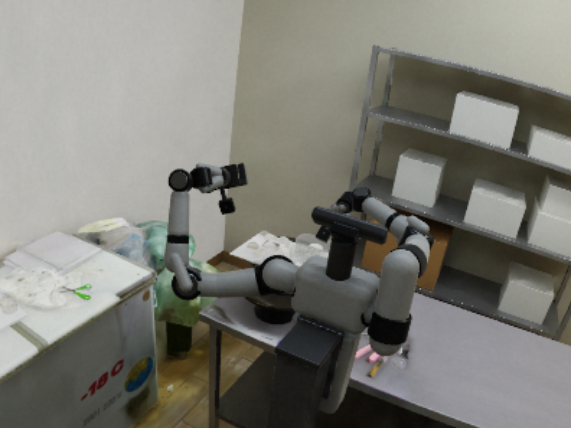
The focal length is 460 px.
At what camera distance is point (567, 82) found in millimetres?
2143

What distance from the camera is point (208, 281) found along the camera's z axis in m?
1.213

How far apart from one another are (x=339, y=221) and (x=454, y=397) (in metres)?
0.876

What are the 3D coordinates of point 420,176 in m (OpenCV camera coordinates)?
(0.731, -0.210, 2.414)

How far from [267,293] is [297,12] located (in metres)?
2.161

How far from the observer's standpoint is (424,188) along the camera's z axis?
2422mm

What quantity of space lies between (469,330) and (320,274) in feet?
3.546

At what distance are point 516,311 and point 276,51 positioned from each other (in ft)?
7.240

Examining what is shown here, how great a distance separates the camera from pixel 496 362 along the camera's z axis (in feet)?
5.281

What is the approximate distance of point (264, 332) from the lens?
1662mm

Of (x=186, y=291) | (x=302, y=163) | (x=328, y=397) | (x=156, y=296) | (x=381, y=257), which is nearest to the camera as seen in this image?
(x=328, y=397)

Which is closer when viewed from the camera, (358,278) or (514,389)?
(358,278)

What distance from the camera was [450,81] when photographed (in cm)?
246.7

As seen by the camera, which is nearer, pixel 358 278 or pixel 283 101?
pixel 358 278

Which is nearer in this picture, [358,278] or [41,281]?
[358,278]

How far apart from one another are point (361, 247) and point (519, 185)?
1.074 meters

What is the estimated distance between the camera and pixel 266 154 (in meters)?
3.201

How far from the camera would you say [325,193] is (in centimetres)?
308.2

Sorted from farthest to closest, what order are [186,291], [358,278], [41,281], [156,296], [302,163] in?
1. [302,163]
2. [156,296]
3. [41,281]
4. [186,291]
5. [358,278]

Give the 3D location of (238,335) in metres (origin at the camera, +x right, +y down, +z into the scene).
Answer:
(-0.176, 0.451, 1.663)

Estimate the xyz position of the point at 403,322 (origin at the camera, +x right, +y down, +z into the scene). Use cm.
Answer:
(26.0, 23.7, 96.8)

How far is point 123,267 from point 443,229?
176.6 cm

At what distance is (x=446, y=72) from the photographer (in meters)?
2.463
